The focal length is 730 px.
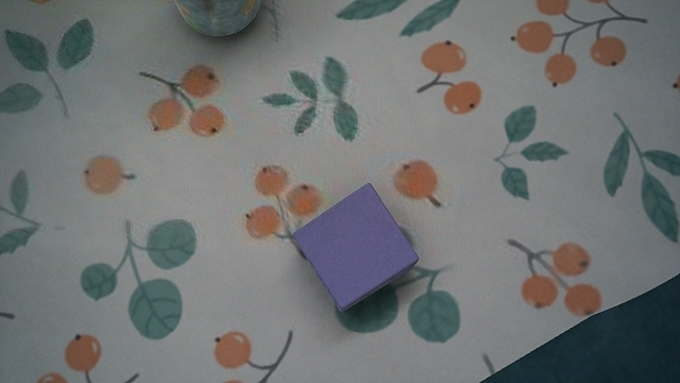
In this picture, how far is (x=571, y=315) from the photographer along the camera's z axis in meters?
0.447

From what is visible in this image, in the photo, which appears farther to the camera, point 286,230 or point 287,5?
point 287,5

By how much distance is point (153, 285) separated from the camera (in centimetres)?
45.5

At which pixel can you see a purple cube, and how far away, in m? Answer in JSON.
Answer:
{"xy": [351, 228], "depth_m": 0.408}

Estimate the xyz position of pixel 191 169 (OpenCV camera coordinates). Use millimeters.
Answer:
(-95, -14, 469)

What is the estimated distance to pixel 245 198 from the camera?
46.5 cm

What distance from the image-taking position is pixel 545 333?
17.53 inches

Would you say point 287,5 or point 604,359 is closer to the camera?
point 604,359

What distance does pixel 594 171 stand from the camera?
46.4cm

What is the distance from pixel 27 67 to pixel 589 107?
0.369 meters

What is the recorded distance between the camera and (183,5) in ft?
1.466

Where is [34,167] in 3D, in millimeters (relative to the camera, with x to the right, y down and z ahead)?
(-197, -15, 471)

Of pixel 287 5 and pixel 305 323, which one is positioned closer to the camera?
pixel 305 323

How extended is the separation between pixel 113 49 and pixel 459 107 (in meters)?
0.232

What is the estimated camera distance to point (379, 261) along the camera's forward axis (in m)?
0.404

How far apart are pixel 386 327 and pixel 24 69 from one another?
29.0 cm

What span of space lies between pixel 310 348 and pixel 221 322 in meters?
0.057

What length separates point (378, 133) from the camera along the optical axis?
472 mm
